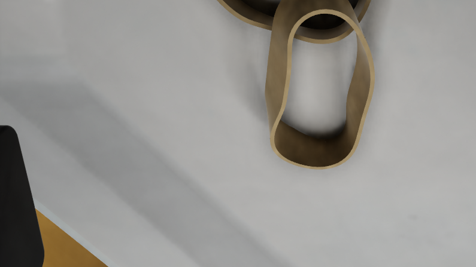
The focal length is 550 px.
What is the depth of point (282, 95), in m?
0.135
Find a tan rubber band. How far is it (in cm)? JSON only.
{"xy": [286, 146], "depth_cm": 15.2}
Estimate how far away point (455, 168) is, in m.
0.164
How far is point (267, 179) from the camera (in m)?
0.165
